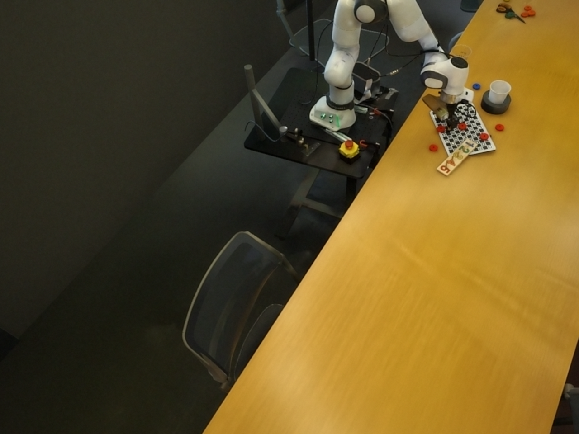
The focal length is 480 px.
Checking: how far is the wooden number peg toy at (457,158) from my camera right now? 6.7 ft
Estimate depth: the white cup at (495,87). 7.2 ft
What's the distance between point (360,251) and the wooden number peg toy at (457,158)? 2.0 ft
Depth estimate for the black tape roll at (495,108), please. 7.1 ft
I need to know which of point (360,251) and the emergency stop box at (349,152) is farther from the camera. the emergency stop box at (349,152)
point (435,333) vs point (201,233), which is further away point (201,233)
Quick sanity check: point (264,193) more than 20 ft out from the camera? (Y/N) N
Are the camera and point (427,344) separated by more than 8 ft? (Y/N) N
